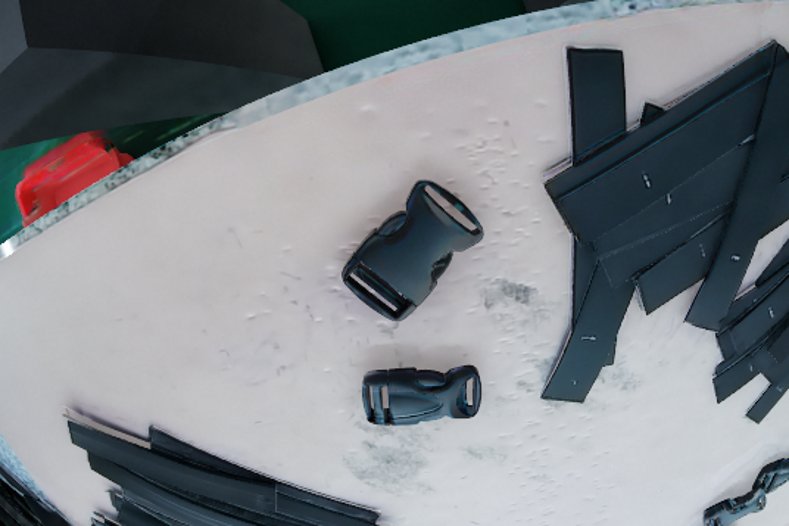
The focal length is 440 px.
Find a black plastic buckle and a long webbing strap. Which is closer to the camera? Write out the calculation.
Black plastic buckle: at (414, 254), depth ≈ 14.1 cm
Long webbing strap: at (738, 338), depth ≈ 16.5 cm
Depths: 14.1 < 16.5
Closer to the camera: black plastic buckle
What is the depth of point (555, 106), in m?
0.14
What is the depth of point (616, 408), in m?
0.18
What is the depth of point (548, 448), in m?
0.19
